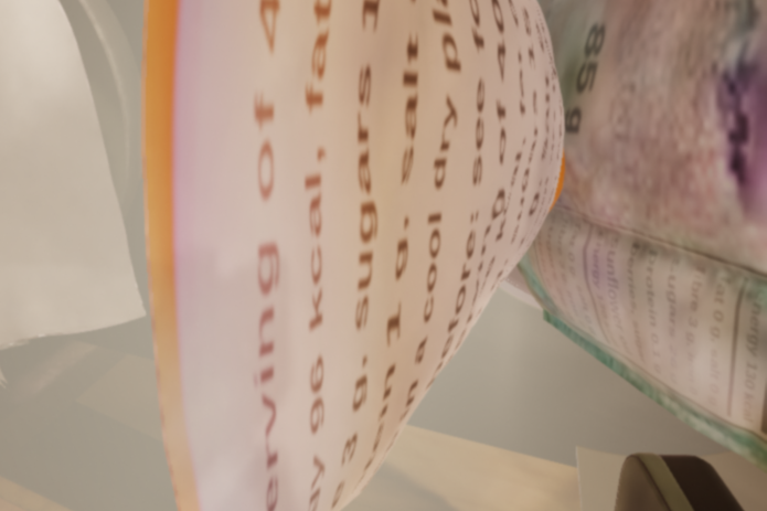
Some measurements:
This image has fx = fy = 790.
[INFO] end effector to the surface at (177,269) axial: 17 mm
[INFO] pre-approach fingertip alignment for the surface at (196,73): 7 mm left / 37 mm up
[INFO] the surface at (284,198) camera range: 98 mm
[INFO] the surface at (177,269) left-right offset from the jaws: 10 mm left
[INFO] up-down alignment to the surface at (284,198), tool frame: 20 mm up
